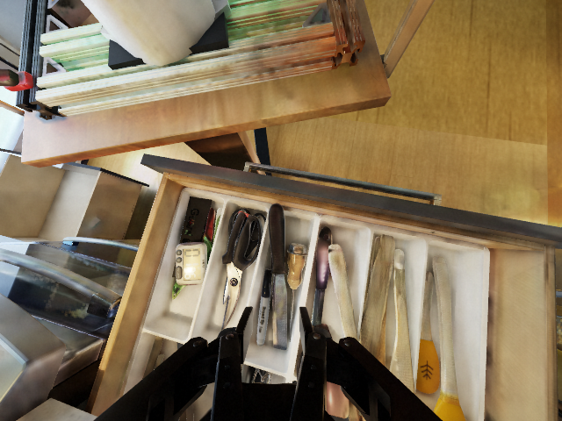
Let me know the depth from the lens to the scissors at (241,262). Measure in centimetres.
32.4 cm.
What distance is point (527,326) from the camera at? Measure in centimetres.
23.4 cm.
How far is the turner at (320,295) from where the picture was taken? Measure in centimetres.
32.0 cm.
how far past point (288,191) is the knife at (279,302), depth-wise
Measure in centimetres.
6.1 cm.
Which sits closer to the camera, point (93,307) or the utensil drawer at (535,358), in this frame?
The utensil drawer at (535,358).
